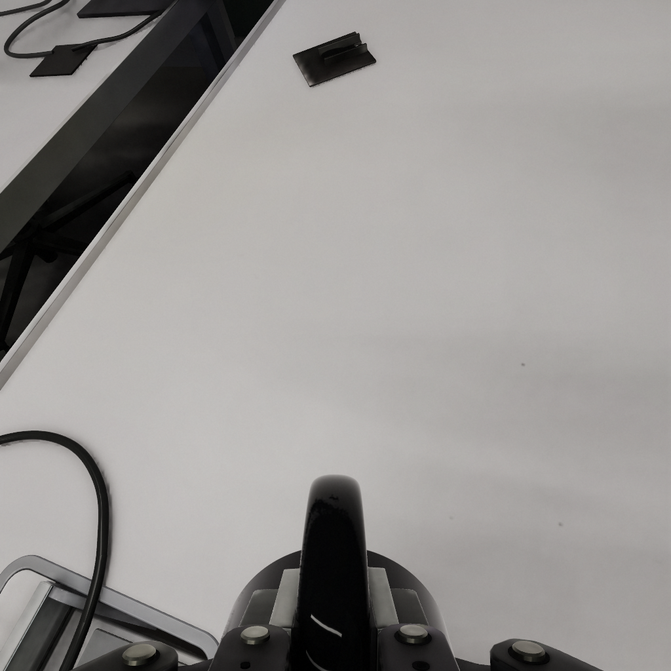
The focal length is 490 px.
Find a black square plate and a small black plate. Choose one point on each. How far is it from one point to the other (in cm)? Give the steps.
Black square plate: pixel (61, 65), depth ~ 66.3 cm
Small black plate: pixel (314, 67), depth ~ 54.3 cm
Gap across the image ~ 35.4 cm
Depth gap = 66.3 - 54.3 = 12.0 cm
Straight-line distance = sqrt(gap across the image**2 + depth gap**2) = sqrt(35.4**2 + 12.0**2) = 37.4 cm
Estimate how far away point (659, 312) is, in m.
0.312
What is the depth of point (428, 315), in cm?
34.3
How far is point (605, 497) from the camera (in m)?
0.261
